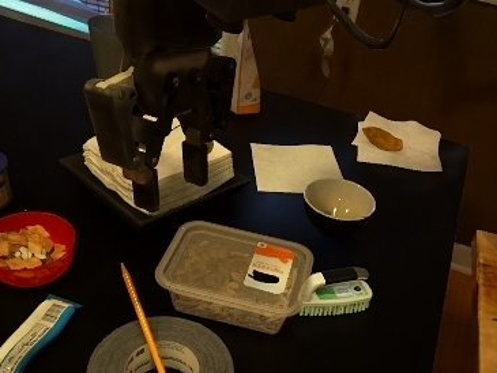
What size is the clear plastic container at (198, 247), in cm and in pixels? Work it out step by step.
Actual size ~ 18.8 cm
Edge pixels: (162, 258), (306, 293)
Apparent size = sqrt((306 - 162)**2 + (293 - 258)**2) = 148 px
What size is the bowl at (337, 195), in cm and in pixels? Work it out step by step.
Actual size ~ 11.5 cm
Edge pixels: (303, 208), (375, 208)
Apparent size = 375 - 303 = 72 px
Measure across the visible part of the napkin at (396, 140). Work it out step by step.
Actual size ~ 17.4 cm
Edge pixels: (357, 135), (438, 147)
Apparent size = sqrt((438 - 357)**2 + (147 - 135)**2) = 82 px
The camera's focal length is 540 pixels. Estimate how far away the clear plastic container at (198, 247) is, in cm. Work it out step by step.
Distance = focal length * actual size / apparent size = 540 * 18.8 / 148 = 68.6 cm
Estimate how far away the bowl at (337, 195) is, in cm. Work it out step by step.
Distance = focal length * actual size / apparent size = 540 * 11.5 / 72 = 86.2 cm
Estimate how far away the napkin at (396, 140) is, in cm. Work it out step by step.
Distance = focal length * actual size / apparent size = 540 * 17.4 / 82 = 114.6 cm
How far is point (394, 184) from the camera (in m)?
1.021
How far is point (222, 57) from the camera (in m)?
0.435
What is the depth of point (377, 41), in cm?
25.7
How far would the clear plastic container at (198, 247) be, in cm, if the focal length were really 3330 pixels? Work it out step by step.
Distance = focal length * actual size / apparent size = 3330 * 18.8 / 148 = 423.0 cm
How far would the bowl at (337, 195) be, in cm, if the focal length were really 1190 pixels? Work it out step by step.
Distance = focal length * actual size / apparent size = 1190 * 11.5 / 72 = 190.1 cm
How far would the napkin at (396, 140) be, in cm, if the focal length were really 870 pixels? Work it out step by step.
Distance = focal length * actual size / apparent size = 870 * 17.4 / 82 = 184.6 cm
